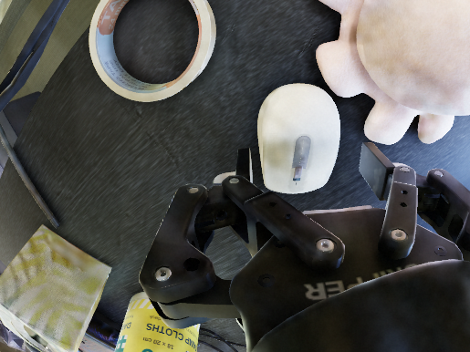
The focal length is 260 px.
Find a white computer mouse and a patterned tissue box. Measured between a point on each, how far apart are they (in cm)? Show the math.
White computer mouse: at (302, 152), depth ≈ 18.3 cm
Patterned tissue box: at (47, 270), depth ≈ 20.1 cm
Difference in the image plane ≈ 30.7 cm
Depth difference = 20.1 − 18.3 = 1.8 cm
Straight-line distance = √(difference in the image plane² + depth difference²) = √(30.7² + 1.8²) = 30.8 cm
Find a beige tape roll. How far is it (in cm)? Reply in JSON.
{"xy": [99, 56], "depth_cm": 14.8}
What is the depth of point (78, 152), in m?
0.204
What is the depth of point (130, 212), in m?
0.237
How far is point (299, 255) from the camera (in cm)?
7.7
